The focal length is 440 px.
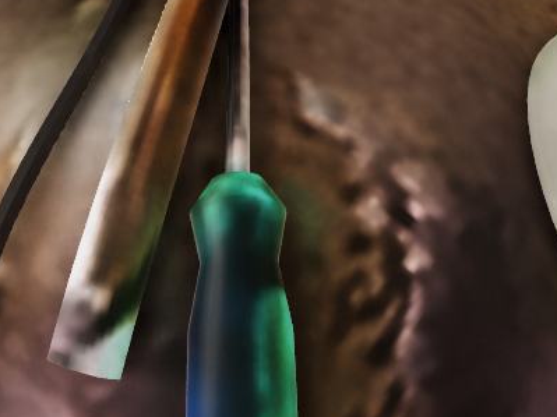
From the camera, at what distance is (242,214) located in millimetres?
104

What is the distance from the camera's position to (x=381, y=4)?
0.168m

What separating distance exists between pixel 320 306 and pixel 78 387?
0.075m

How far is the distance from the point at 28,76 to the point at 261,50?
8.7cm

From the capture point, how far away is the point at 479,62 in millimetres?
165

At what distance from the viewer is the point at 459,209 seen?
14.2 centimetres

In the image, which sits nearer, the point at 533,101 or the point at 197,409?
the point at 197,409

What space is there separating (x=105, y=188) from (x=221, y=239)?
0.034 m

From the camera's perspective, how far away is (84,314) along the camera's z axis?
9.6 centimetres

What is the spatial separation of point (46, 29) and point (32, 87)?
0.028 metres

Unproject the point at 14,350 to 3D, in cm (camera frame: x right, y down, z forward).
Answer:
(-7.9, 4.3, 10.9)

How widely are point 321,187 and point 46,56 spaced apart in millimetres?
113

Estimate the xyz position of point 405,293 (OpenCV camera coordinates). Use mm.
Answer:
(40, 26, 130)

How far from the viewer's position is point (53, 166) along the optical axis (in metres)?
0.129

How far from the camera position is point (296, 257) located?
0.130 metres

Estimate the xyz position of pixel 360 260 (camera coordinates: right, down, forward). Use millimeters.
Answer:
(25, 16, 132)

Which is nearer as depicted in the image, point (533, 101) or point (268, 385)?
point (268, 385)

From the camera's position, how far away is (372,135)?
0.479 ft

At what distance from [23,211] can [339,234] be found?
0.101 m

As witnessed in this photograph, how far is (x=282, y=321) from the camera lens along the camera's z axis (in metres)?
0.100
